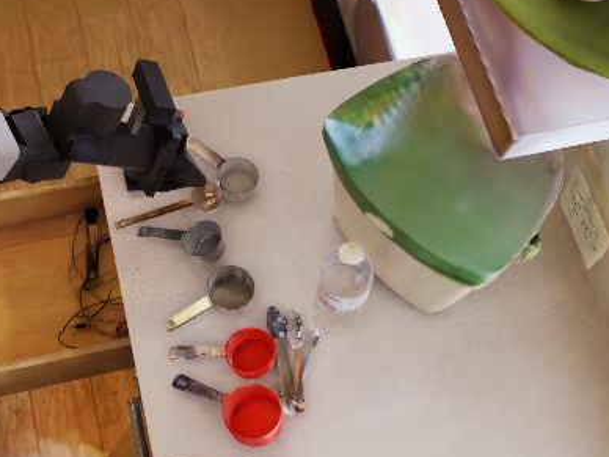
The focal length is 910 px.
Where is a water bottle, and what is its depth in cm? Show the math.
Pixel: (349, 294)
Opposite edges: (315, 287), (365, 299)
Size in pixels = sqrt((365 - 315)**2 + (299 - 287)**2) = 51 px
Physical size ~ 6.2 cm
Distance = focal length * physical size / size in pixels = 910 * 6.2 / 51 = 110.6 cm
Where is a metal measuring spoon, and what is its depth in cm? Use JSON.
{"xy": [211, 200], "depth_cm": 123.1}
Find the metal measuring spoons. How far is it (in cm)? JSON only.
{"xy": [288, 327], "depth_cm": 118.3}
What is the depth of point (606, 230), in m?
1.182
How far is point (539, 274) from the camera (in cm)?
125.2
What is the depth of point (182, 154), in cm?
114.2
